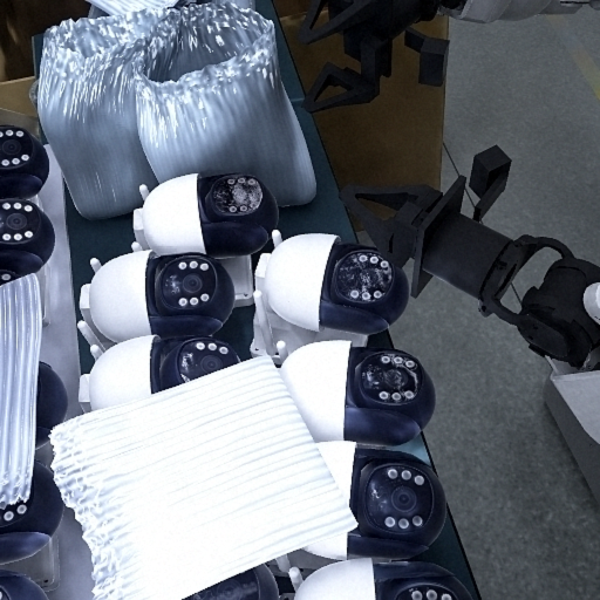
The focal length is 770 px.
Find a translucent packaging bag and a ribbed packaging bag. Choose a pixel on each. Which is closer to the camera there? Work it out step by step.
Translucent packaging bag: pixel (229, 90), depth ≈ 91.3 cm
Ribbed packaging bag: pixel (246, 477), depth ≈ 70.4 cm
Comparison: 70.4 < 91.3
Closer to the camera: ribbed packaging bag
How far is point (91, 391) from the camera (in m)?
0.818
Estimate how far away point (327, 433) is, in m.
0.789
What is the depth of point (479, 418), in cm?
178.4
